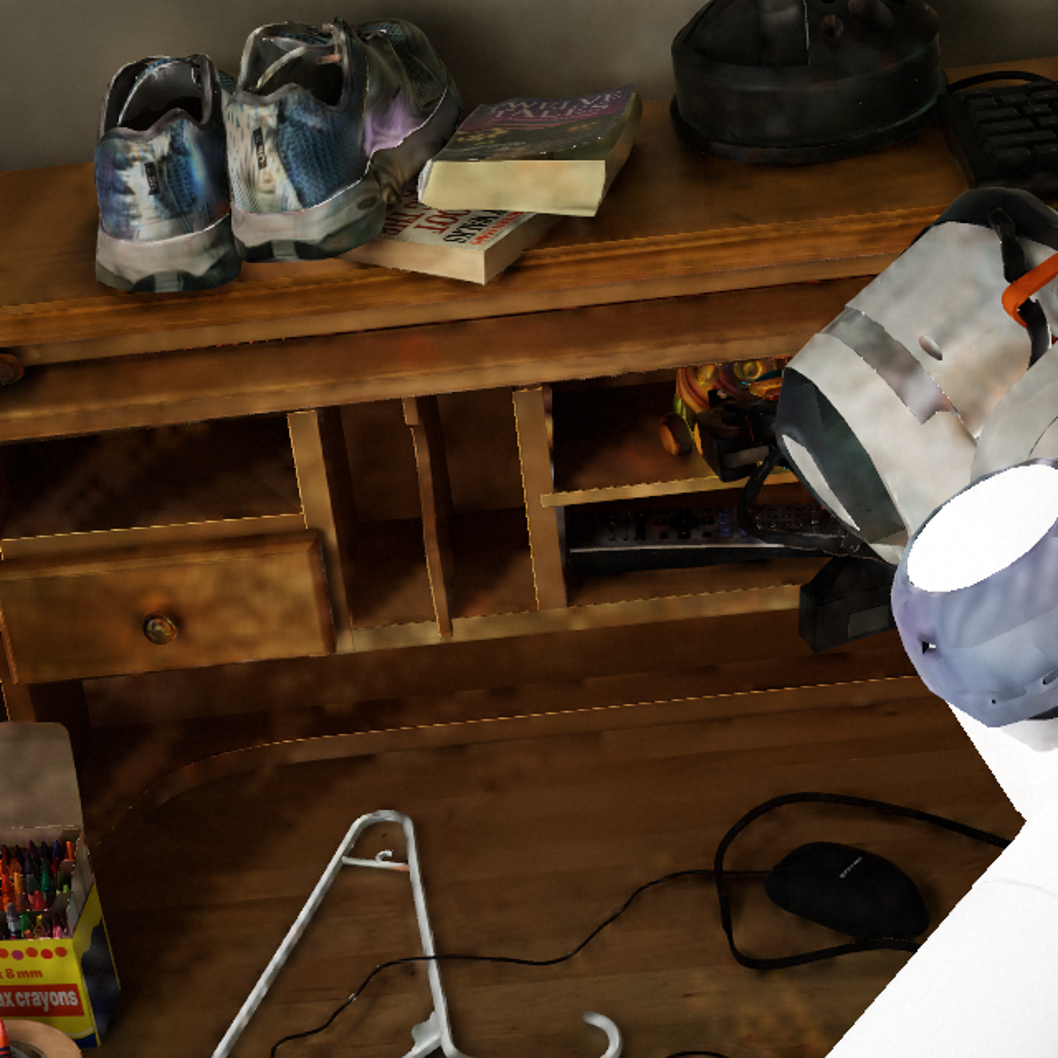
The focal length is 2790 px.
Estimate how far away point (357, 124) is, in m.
1.594
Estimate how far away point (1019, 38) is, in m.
1.833
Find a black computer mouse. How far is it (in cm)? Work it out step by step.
Pixel: (852, 895)
Edges: (779, 863), (930, 920)
Size in pixels = √((930 − 779)² + (920 − 863)²) = 161 px
True size ≈ 10.3 cm
Depth = focal length × true size / size in pixels = 2790 × 10.3 / 161 = 178.5 cm
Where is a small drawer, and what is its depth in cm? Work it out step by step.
Pixel: (96, 635)
Edges: (159, 543), (172, 669)
Size in pixels = √((172 − 159)² + (669 − 543)²) = 127 px
True size ≈ 8.3 cm
Depth = focal length × true size / size in pixels = 2790 × 8.3 / 127 = 182.3 cm
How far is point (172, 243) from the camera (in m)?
1.596
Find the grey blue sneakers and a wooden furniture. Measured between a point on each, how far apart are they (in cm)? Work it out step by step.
Grey blue sneakers: pixel (354, 103), depth ≈ 159.3 cm
Wooden furniture: pixel (463, 344), depth ≈ 163.2 cm
Difference across the image ≈ 14.8 cm
Depth difference = 163.2 − 159.3 = 3.9 cm
Total distance = √(difference across the image² + depth difference²) = √(14.8² + 3.9²) = 15.3 cm
